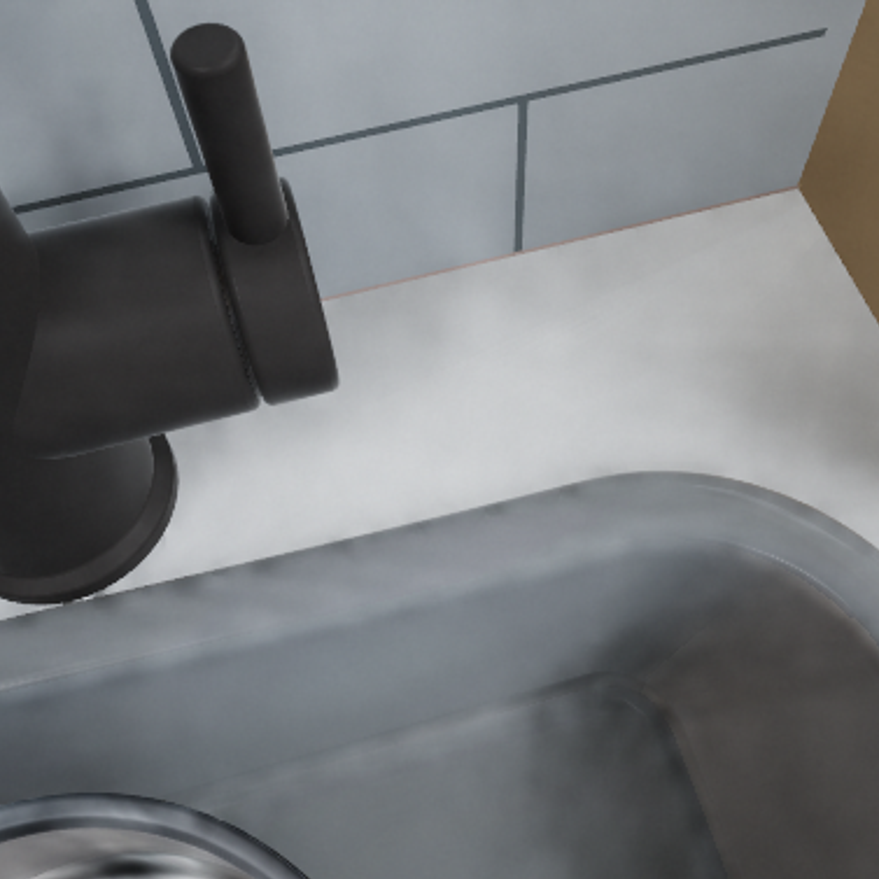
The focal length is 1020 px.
The distance between the camera and the tap lever comes out to four inches.
The true length of the tap lever, not its pixel size, is two inches.
